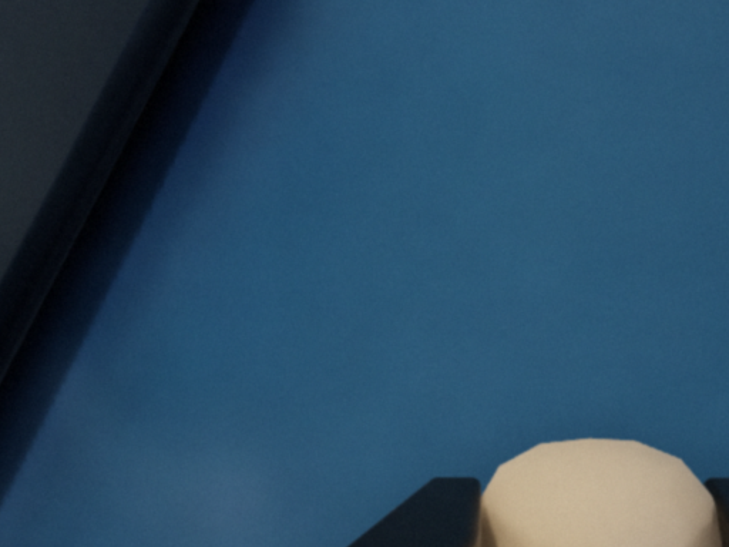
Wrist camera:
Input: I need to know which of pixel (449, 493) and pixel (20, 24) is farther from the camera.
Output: pixel (20, 24)
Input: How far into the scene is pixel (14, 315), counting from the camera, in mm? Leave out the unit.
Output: 148
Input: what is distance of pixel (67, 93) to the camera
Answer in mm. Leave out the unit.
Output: 151
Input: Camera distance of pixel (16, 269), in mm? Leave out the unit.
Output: 147
